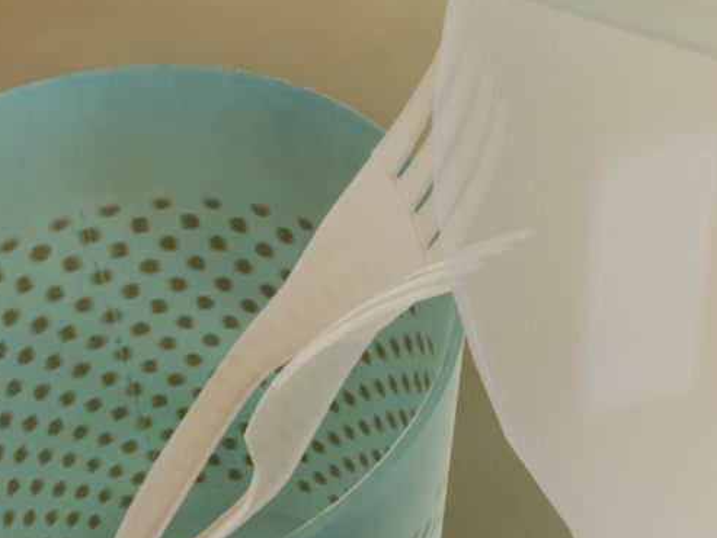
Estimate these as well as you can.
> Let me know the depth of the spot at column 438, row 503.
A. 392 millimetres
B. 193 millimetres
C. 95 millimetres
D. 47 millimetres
B
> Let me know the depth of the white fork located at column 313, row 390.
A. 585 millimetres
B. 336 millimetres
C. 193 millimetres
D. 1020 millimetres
C
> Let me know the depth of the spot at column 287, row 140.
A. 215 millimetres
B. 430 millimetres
A
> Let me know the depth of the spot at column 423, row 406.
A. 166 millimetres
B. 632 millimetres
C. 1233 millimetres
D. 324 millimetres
A
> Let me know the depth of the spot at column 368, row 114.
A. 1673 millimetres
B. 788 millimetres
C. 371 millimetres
C
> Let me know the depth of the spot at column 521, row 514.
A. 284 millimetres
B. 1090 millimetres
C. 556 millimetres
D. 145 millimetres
A
